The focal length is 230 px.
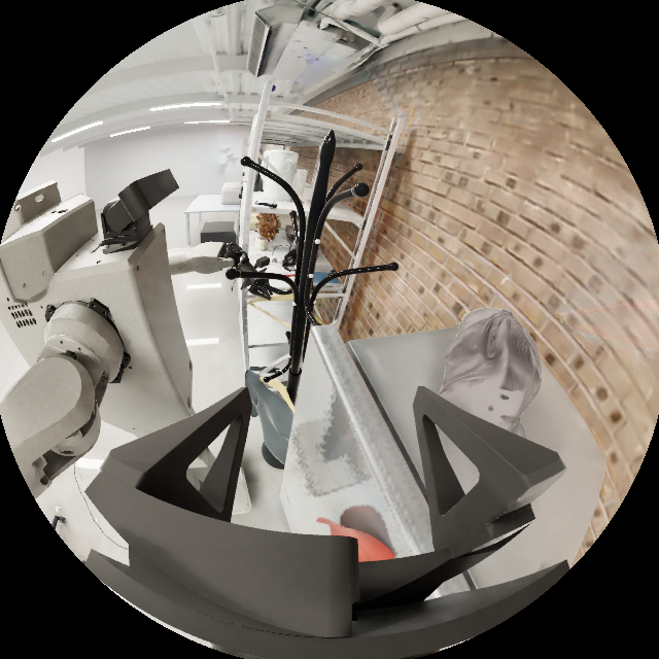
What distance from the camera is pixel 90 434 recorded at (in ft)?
0.549

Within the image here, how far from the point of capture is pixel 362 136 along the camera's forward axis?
2.550ft

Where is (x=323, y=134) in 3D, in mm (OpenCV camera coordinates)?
(-34, -1160, 1056)

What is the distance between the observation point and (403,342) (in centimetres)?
34.5

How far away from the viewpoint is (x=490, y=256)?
0.595 metres

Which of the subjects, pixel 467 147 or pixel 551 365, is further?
pixel 467 147

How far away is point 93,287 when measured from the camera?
20.2 cm

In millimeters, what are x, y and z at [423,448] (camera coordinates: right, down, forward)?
(44, 55, 93)

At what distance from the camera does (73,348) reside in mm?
182

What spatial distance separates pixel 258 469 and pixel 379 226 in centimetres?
170.6

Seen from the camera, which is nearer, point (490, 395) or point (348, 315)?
point (490, 395)

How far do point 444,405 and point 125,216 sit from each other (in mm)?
397

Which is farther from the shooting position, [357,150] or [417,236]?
[357,150]

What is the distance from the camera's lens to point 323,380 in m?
0.250

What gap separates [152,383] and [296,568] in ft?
1.570

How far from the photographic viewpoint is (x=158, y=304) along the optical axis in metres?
0.328

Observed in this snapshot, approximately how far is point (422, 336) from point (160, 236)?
49.0cm

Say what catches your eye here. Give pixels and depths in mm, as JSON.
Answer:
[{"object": "metal shelving rack", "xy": [287, 131], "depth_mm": 1124}, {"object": "black coat rack", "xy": [314, 232], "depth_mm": 469}, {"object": "brown spiky ball", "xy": [271, 222], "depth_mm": 1469}]
